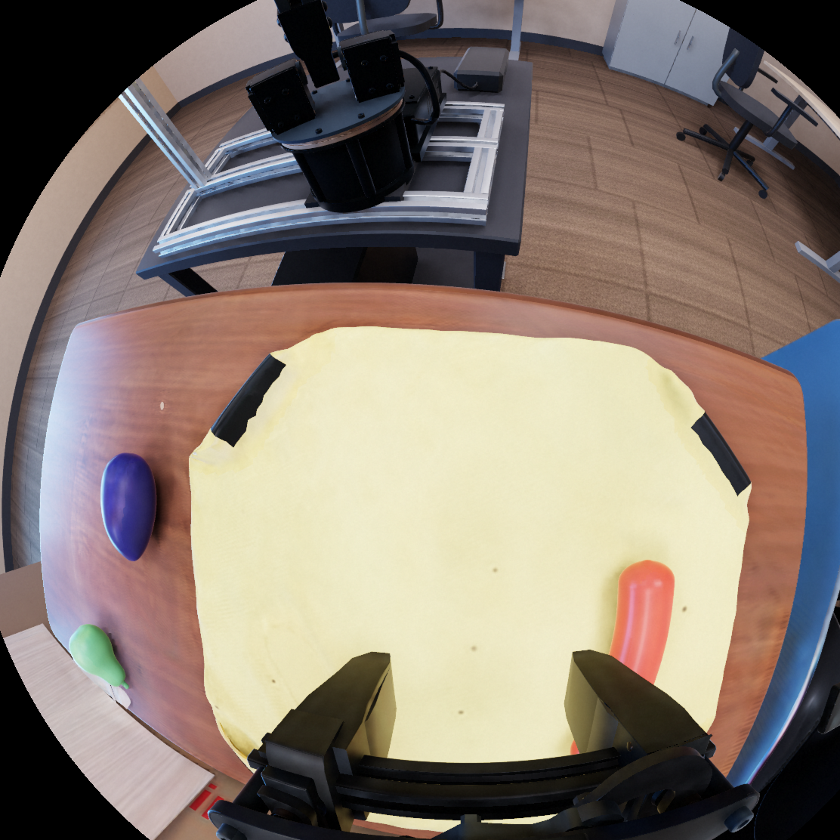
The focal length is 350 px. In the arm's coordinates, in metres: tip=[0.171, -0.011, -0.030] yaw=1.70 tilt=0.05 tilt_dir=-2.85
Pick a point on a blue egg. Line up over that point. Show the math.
Blue egg: pixel (128, 486)
Where the gripper would land: (478, 626)
Error right in the picture: about -0.185 m
Error up in the picture: about 0.054 m
Picture right, in the arm's axes = (cos(yaw), sin(yaw)) = (cos(1.70), sin(1.70)) = (-0.129, 0.992)
Picture up, in the arm's axes = (-sin(yaw), cos(yaw)) = (-0.992, -0.129)
Move = error right * picture right + error up * picture up = -0.185 * (-0.129, 0.992) + 0.054 * (-0.992, -0.129) = (-0.030, -0.190) m
New position = tip + move = (0.171, -0.011) + (-0.030, -0.190) = (0.141, -0.201) m
Distance to move = sqrt((-0.030)^2 + (-0.190)^2) = 0.192 m
Already lined up (within 0.02 m)? 0.192 >= 0.02, so no
